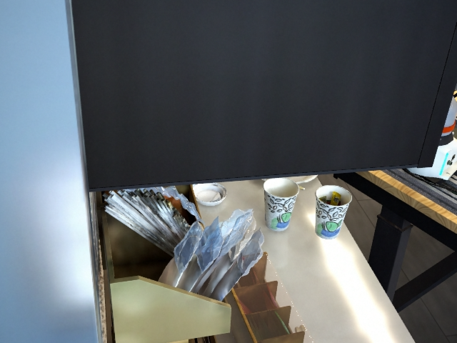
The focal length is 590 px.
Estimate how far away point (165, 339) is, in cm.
83.6
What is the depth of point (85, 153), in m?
0.522
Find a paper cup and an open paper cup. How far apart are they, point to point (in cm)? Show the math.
Paper cup: pixel (328, 227), depth ≈ 143.4 cm
Open paper cup: pixel (280, 191), depth ≈ 149.0 cm
Offset in the image plane ≈ 14.1 cm
Depth offset = 149.0 − 143.4 = 5.6 cm
Total distance = √(offset in the image plane² + depth offset²) = √(14.1² + 5.6²) = 15.2 cm
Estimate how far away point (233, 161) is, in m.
0.569
